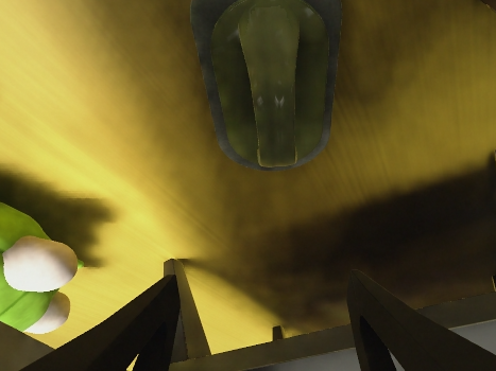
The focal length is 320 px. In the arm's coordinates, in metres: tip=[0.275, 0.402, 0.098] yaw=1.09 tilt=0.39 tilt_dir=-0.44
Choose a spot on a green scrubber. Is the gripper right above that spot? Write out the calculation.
Green scrubber: at (284, 42)
Spot straight below the gripper: (260, 133)
Gap right in the picture ≈ 0.012 m
Gap up in the picture ≈ 0.039 m
Picture right, in the arm's axes = (cos(yaw), sin(yaw)) = (cos(1.09), sin(1.09)) = (0.462, 0.887)
Picture up, in the arm's axes = (-sin(yaw), cos(yaw)) = (-0.887, 0.462)
Move = gap right × picture right + gap up × picture up = 0.012 × (0.462, 0.887) + 0.039 × (-0.887, 0.462) = (-0.029, 0.029) m
Target = tip + move = (0.275, 0.402) + (-0.029, 0.029) = (0.246, 0.431) m
Length of the move = √((-0.029)² + 0.029²) = 0.041 m
Lined up (within 0.02 m)? 0.041 ≥ 0.02, so no
